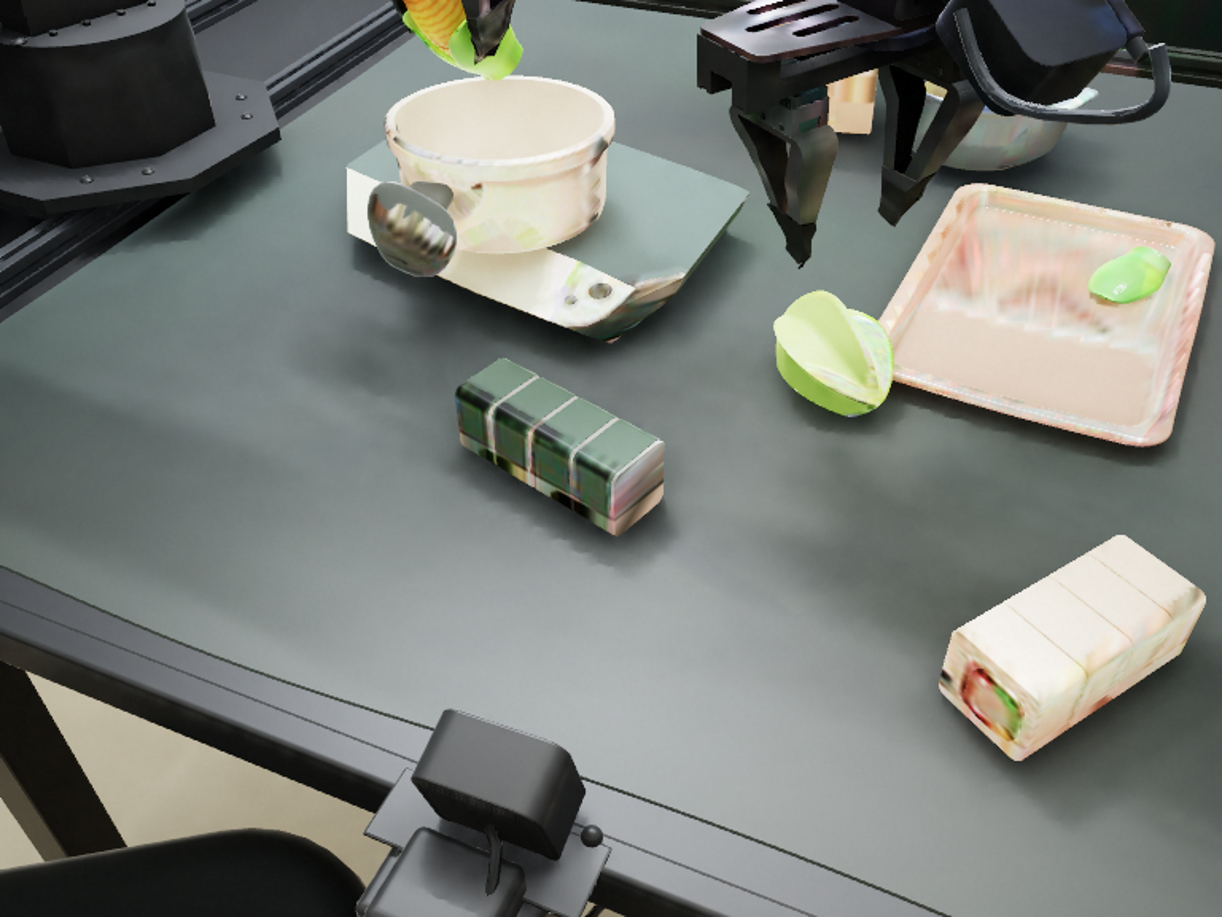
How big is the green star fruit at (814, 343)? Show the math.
Actual span ≈ 6.8 cm
Opposite edges: (774, 320), (889, 387)
Span in the image = √((889 - 774)² + (387 - 320)²) = 133 px
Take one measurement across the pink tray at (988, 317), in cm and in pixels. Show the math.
Actual span ≈ 14.9 cm
Opposite edges: (907, 274), (1193, 343)
Span in the image = √((1193 - 907)² + (343 - 274)²) = 294 px
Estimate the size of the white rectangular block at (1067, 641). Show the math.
Actual span ≈ 9.7 cm
Opposite edges: (962, 712), (1174, 570)
Span in the image = √((1174 - 962)² + (712 - 570)²) = 255 px
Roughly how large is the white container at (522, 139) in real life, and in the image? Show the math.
Actual span ≈ 13.2 cm
Opposite edges: (369, 197), (614, 134)
Span in the image = √((614 - 369)² + (197 - 134)²) = 253 px
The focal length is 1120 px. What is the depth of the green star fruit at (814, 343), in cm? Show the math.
Distance from the camera = focal length · actual span / span in the image = 1120 · 6.8 / 133 = 57.3 cm
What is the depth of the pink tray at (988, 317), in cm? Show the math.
Distance from the camera = focal length · actual span / span in the image = 1120 · 14.9 / 294 = 56.8 cm
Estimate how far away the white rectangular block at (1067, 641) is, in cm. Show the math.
Distance from the camera = focal length · actual span / span in the image = 1120 · 9.7 / 255 = 42.6 cm
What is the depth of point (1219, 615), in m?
0.453
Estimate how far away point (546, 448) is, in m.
0.487
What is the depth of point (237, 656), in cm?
44.6
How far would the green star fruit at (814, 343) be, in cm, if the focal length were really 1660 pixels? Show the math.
Distance from the camera = focal length · actual span / span in the image = 1660 · 6.8 / 133 = 84.9 cm
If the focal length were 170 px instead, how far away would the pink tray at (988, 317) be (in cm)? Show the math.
Distance from the camera = focal length · actual span / span in the image = 170 · 14.9 / 294 = 8.6 cm
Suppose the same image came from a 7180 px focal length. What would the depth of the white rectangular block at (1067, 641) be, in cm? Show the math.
Distance from the camera = focal length · actual span / span in the image = 7180 · 9.7 / 255 = 273.1 cm
